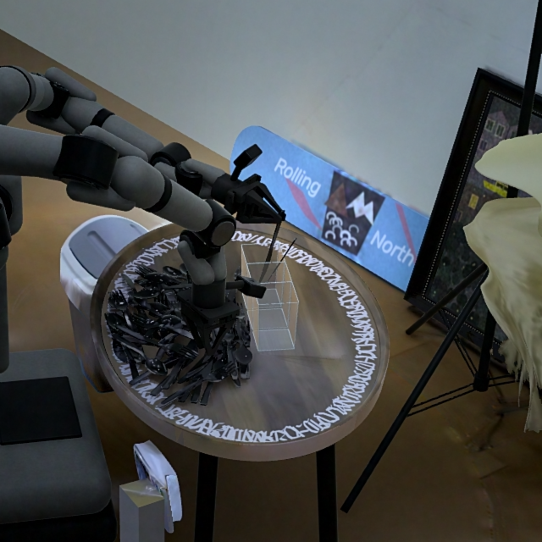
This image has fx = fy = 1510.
> Give the 3D distance separating point (417, 239) and the black fork @ (174, 396). (in m) Digits only.
1.23
> Distance of the tall box @ (135, 527) relative to the white package @ (151, 461)? (in m) Digits only.
0.11
> Estimate the distance from the camera to the black fork @ (174, 396). (in m) Digits only.
2.60
> Tell me the distance from the viewpoint to the white package @ (151, 461). (in m) Digits only.
2.52
> The black tripod stand @ (483, 366) to the black spoon @ (244, 356), how far? (in m) Digits only.
0.70
> What's the depth to the tall box @ (135, 527)? (in m) Digits only.
2.46
> How long would a straight line from point (179, 516) to point (74, 262) be? (in m) Digits only.
0.82
